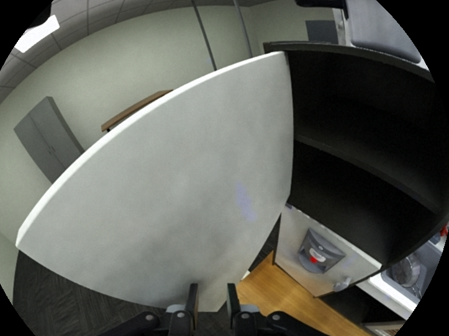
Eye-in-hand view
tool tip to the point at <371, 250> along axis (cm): 7
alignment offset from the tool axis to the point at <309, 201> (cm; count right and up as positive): (20, 6)
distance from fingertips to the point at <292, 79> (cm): 29
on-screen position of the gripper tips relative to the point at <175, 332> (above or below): above
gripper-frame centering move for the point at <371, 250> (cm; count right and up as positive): (29, -4)
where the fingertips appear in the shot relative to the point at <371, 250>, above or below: below
